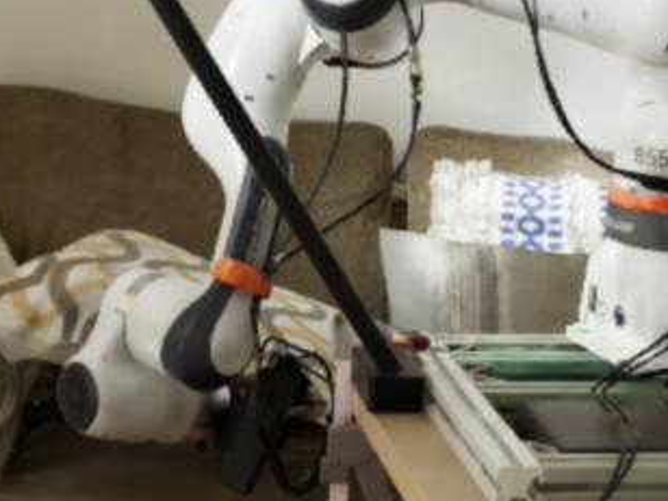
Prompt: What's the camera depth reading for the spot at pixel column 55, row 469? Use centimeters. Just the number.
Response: 226

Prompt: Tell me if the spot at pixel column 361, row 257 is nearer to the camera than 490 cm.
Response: yes

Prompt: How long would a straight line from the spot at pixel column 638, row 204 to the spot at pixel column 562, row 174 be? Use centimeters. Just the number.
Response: 89

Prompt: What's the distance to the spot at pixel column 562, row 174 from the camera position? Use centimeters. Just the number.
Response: 259

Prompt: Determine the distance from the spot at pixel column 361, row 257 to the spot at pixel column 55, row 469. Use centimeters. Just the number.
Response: 57

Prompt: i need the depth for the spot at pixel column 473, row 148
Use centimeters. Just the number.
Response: 264

